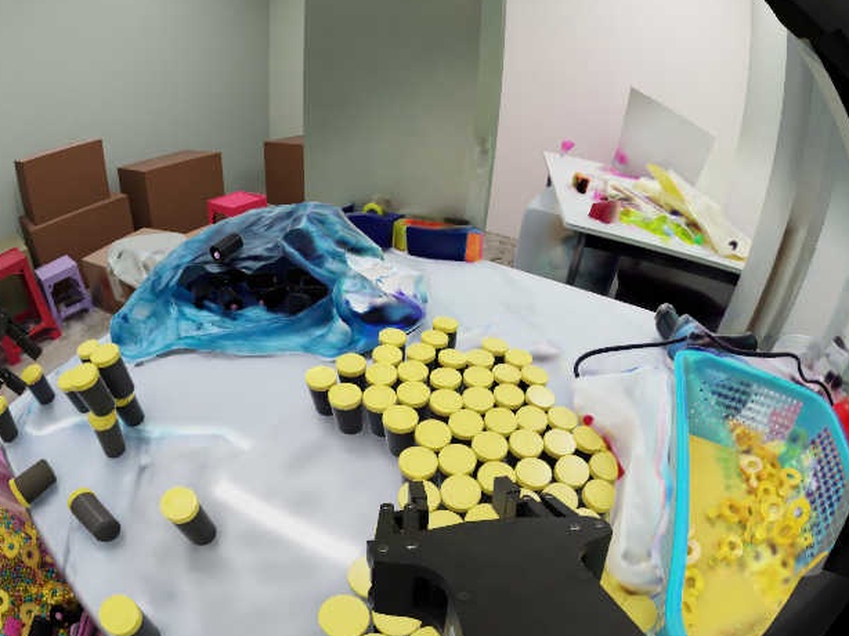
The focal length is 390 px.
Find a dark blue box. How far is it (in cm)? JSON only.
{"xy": [447, 241], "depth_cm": 73.6}
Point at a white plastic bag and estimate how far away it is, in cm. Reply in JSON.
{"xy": [628, 421], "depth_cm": 28.7}
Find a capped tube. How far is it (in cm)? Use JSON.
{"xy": [137, 632], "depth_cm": 14.8}
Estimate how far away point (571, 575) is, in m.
0.082
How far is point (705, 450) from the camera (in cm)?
32.1
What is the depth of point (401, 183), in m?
0.804
